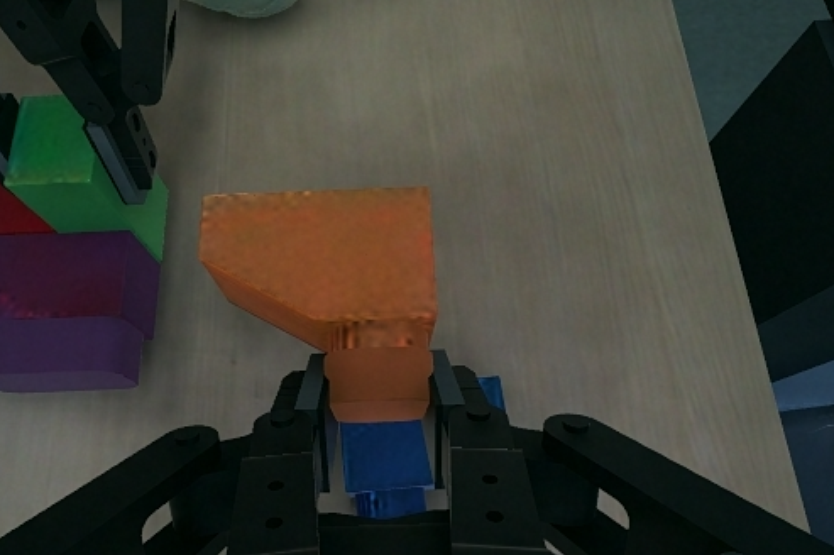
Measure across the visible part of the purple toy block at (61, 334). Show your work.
Physical size ≈ 6.2 cm
Opposite edges: (58, 233), (64, 390)
Size in pixels = sqrt((64 - 58)^2 + (390 - 233)^2) = 157 px
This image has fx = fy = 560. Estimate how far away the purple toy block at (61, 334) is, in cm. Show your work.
Distance from the camera = focal length * physical size / size in pixels = 560 * 6.2 / 157 = 22.1 cm
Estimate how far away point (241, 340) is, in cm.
25.7
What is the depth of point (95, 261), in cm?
21.9
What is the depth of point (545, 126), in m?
0.29
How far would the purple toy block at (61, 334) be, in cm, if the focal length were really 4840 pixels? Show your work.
Distance from the camera = focal length * physical size / size in pixels = 4840 * 6.2 / 157 = 191.1 cm
